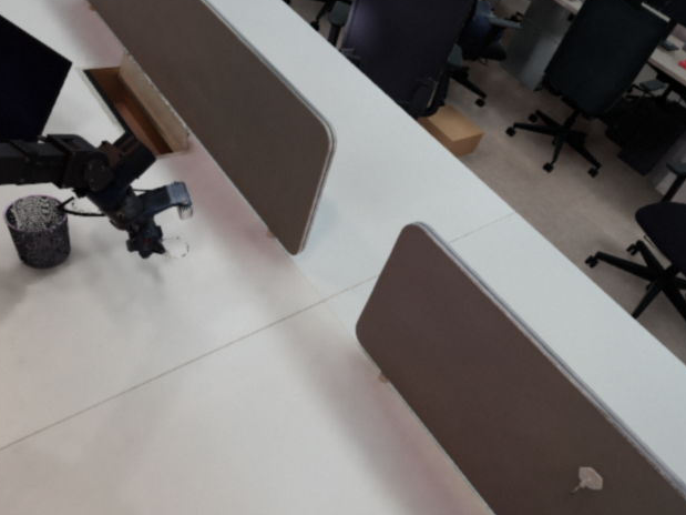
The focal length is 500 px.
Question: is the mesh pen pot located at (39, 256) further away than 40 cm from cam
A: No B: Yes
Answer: B: Yes

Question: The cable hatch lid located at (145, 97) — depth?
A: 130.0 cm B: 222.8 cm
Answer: A: 130.0 cm

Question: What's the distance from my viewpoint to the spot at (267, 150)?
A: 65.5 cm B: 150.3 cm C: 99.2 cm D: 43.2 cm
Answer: C: 99.2 cm

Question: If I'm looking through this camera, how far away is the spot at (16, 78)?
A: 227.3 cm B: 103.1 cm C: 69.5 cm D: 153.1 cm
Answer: B: 103.1 cm

